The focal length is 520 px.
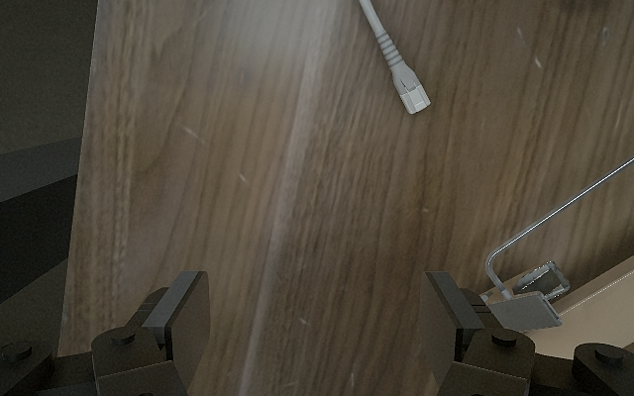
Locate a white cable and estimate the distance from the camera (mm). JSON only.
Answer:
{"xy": [418, 97], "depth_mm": 260}

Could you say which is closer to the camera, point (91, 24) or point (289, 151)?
point (289, 151)

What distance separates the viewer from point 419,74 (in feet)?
0.879

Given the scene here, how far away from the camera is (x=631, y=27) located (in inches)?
10.32

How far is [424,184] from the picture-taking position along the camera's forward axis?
280 millimetres

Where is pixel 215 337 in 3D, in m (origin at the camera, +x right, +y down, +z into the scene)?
(-0.058, 0.080, 0.300)

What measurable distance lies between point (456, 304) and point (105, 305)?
23.2 centimetres

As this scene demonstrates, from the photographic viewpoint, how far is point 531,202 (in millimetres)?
282

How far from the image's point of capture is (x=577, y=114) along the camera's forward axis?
27.2 cm

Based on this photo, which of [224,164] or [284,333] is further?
[284,333]

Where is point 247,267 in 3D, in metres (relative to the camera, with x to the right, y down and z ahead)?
(-0.039, 0.039, 0.291)

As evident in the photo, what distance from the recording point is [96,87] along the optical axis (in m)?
0.270

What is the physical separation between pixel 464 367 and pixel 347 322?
21.4cm

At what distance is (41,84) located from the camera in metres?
1.123

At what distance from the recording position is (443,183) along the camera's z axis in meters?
0.280

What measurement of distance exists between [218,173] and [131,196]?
4.9 centimetres

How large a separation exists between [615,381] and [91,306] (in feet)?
0.900
